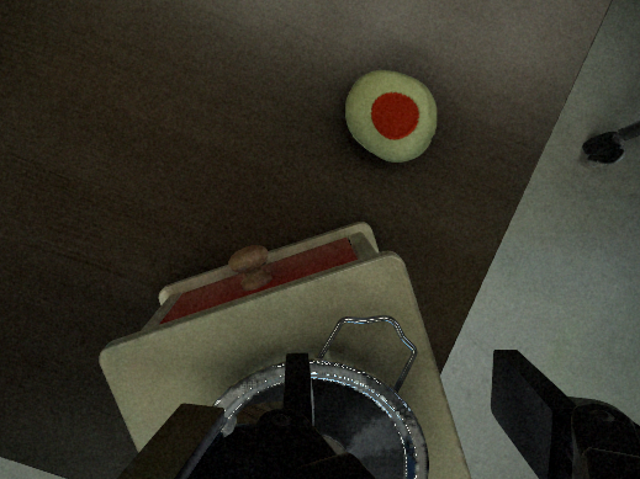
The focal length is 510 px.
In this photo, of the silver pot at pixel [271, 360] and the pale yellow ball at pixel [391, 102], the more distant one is the pale yellow ball.
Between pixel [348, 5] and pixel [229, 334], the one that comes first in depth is pixel [229, 334].
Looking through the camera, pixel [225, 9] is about 30.5 centimeters away.
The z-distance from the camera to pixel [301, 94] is 31.7 centimeters.
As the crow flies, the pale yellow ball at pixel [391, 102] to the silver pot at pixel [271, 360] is 15.7 centimeters.
